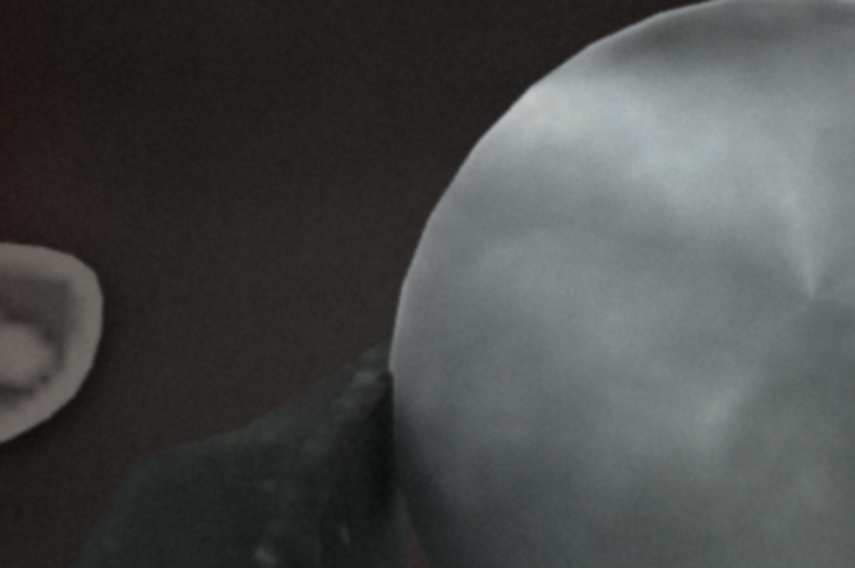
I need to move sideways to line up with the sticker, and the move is 4 inches left.
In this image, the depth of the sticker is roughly 9 inches.
